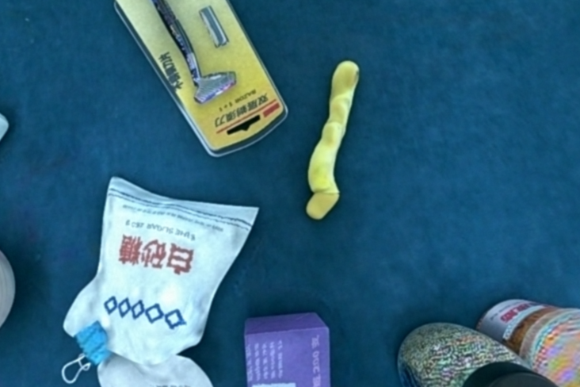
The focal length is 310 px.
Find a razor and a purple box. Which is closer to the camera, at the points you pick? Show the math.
Razor: pixel (174, 21), depth ≈ 28.7 cm
Purple box: pixel (298, 354), depth ≈ 24.9 cm
Depths: 24.9 < 28.7
Answer: purple box
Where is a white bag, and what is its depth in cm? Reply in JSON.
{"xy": [189, 250], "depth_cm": 25.2}
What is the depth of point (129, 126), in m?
0.31
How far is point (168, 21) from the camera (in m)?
0.29
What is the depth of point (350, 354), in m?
0.30
